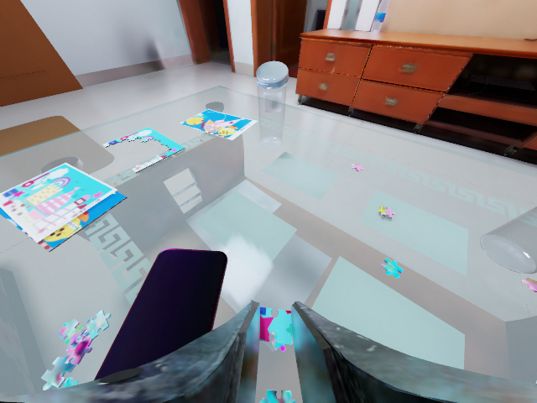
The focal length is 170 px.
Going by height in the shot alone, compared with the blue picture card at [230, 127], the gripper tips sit lower.
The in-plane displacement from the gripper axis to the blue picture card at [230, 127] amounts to 0.098 m left and 0.109 m up.
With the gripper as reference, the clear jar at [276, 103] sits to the right.
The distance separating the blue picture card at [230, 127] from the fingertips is 0.416 m.
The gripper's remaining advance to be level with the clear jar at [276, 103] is 0.262 m.
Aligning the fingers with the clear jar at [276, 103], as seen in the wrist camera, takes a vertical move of 0.138 m up.
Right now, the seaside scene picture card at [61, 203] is 0.358 m from the gripper tips.
